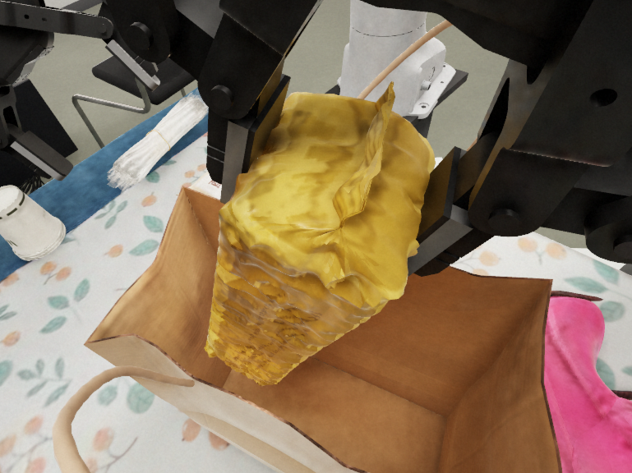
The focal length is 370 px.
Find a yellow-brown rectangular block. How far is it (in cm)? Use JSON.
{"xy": [371, 167], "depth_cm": 7.4}
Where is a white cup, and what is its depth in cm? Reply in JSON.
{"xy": [2, 211], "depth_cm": 48.5}
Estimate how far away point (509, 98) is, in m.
0.062
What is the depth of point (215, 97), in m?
0.074
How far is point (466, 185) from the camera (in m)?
0.076
